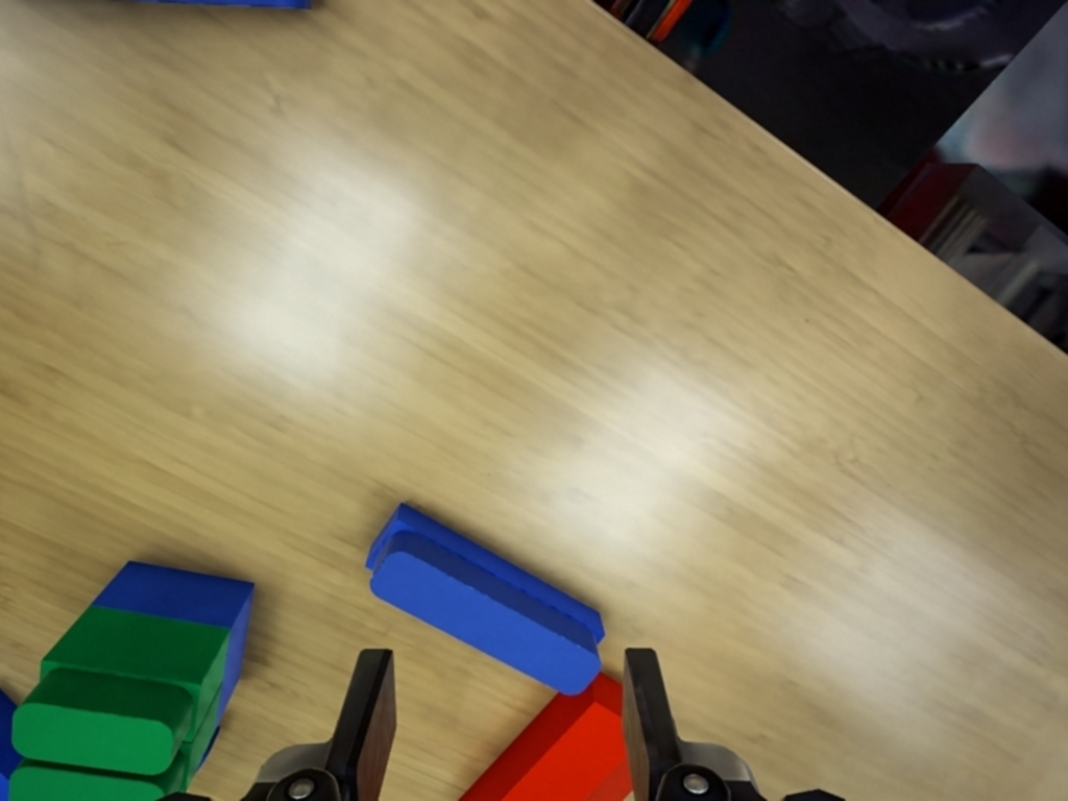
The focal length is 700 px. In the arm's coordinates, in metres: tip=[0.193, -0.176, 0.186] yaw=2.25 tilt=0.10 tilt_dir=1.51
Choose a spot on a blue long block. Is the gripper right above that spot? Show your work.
Blue long block: pixel (433, 564)
Spot straight below the gripper: (495, 415)
Offset right in the picture ≈ -0.031 m
Offset up in the picture ≈ -0.059 m
Picture right, in the arm's axes = (cos(yaw), sin(yaw)) = (cos(2.25), sin(2.25)) = (-0.628, 0.778)
Picture up, in the arm's axes = (-sin(yaw), cos(yaw)) = (-0.778, -0.628)
Move = offset right × picture right + offset up × picture up = -0.031 × (-0.628, 0.778) + (-0.059) × (-0.778, -0.628) = (0.065, 0.013) m
Goal = tip + move = (0.193, -0.176) + (0.065, 0.013) = (0.258, -0.163) m
Distance to move = √(0.065² + 0.013²) = 0.066 m
Lined up (within 0.02 m)? 0.066 ≥ 0.02, so no
